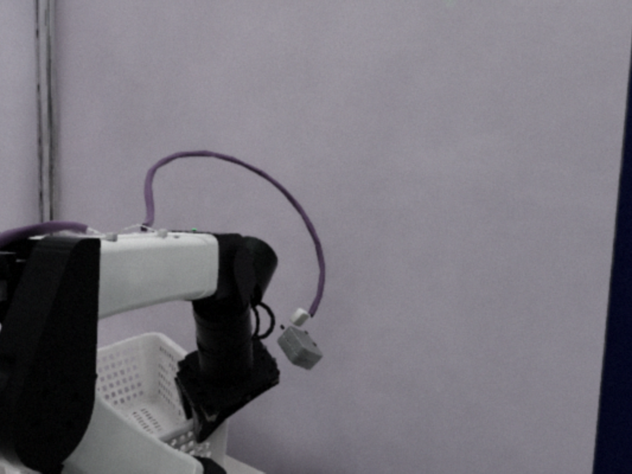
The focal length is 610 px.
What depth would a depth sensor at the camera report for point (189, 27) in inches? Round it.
37 inches or so.

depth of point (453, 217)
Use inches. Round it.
About 27 inches from the camera.

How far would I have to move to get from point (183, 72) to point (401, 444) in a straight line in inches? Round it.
My estimate is 25 inches.

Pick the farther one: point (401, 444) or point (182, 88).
I'd go with point (182, 88).

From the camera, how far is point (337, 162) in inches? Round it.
Estimated at 31 inches.

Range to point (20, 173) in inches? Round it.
The camera is 47 inches from point (20, 173).

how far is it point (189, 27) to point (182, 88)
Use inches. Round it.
approx 4 inches

